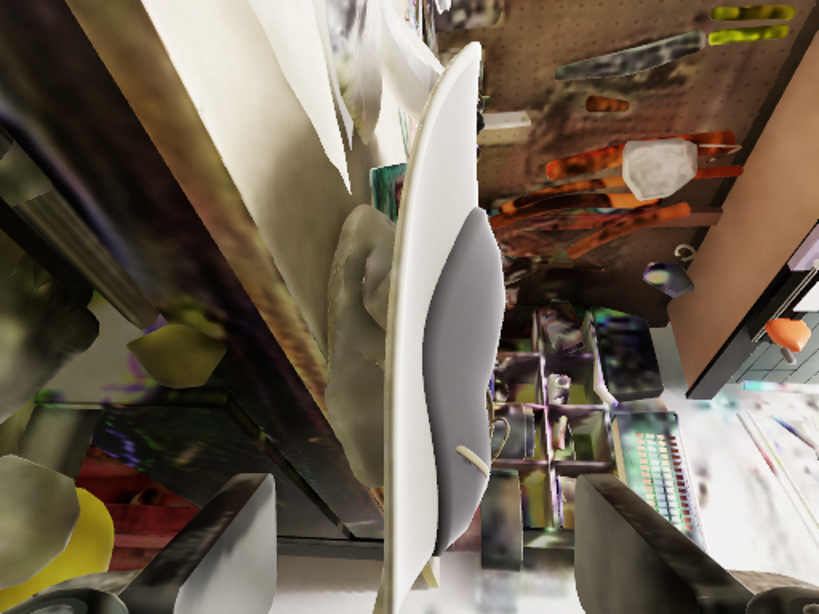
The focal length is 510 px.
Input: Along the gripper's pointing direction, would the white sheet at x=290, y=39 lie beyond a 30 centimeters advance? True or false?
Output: false
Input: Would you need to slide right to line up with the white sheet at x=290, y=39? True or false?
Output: false
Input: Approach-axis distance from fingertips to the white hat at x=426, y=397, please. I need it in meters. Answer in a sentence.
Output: The axial distance from the jaws to the white hat at x=426, y=397 is 0.123 meters.
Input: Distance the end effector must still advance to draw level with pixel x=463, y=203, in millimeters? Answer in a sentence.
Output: Projected onto the approach axis, the distance from the fingertips to pixel x=463, y=203 comes to 158 millimeters.
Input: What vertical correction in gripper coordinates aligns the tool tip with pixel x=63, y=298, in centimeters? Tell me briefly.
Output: Shift 3.9 centimeters up.
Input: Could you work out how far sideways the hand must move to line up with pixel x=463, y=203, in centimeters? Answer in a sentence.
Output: The horizontal offset in the image from the tool tip to pixel x=463, y=203 is 2.3 centimeters to the right.
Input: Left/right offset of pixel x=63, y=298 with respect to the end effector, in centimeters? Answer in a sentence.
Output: The left/right displacement of pixel x=63, y=298 relative to the tool tip is 15.6 centimeters to the left.
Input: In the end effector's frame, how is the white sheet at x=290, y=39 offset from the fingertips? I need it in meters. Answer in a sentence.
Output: Move the gripper 0.050 meters to the left, 0.141 meters up and 0.114 meters forward.
